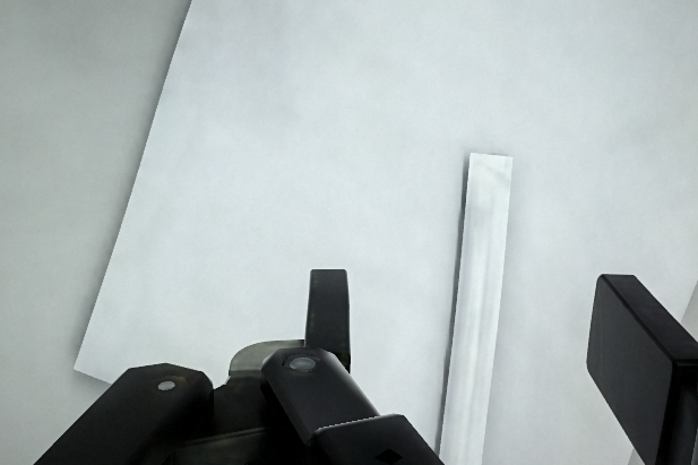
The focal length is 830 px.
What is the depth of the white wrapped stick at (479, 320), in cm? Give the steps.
True span ≈ 1.4 cm
Opposite edges: (454, 318), (497, 323)
Apparent span = √((497 − 454)² + (323 − 318)²) = 43 px
Distance = focal length × true span / apparent span = 830 × 1.4 / 43 = 27.0 cm
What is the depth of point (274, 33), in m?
0.268
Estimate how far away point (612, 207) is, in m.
0.270
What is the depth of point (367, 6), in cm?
27.0
